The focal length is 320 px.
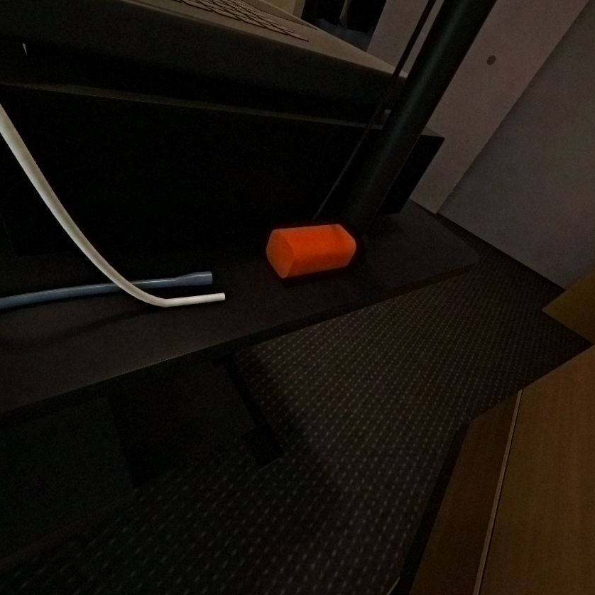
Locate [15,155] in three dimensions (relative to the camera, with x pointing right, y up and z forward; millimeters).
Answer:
(-103, 52, 111)

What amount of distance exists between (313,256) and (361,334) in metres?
1.03

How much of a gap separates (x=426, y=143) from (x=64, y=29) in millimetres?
286

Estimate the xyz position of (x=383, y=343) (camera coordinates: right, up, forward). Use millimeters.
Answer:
(326, -173, 1234)

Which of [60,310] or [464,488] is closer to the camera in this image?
[60,310]

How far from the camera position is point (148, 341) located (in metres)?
0.17

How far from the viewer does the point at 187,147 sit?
0.588 feet

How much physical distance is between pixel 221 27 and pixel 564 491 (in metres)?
0.72

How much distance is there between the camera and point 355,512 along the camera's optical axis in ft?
2.58

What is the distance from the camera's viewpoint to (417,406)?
42.41 inches

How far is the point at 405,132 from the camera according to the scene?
0.23m

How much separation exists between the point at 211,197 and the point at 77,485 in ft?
1.84

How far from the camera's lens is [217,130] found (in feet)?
0.60

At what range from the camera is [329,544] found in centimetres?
72.5

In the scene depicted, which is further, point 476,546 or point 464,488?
point 464,488

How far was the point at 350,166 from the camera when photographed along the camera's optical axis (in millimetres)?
271
